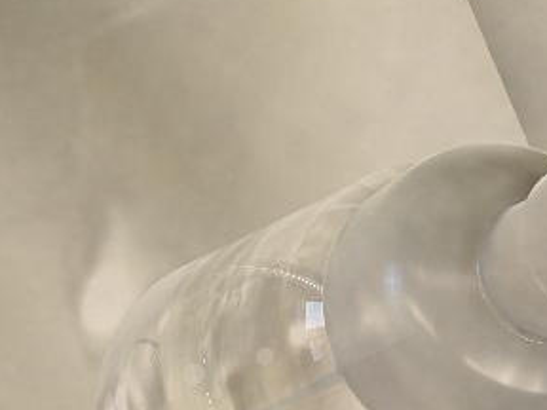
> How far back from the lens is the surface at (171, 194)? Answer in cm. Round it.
32 cm.
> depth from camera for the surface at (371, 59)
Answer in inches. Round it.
13 in.
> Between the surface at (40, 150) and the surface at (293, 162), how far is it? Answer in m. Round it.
0.06 m.
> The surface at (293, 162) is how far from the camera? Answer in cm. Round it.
33 cm.
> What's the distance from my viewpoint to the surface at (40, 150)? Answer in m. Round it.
0.32 m.
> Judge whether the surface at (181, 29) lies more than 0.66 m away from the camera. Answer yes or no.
No.
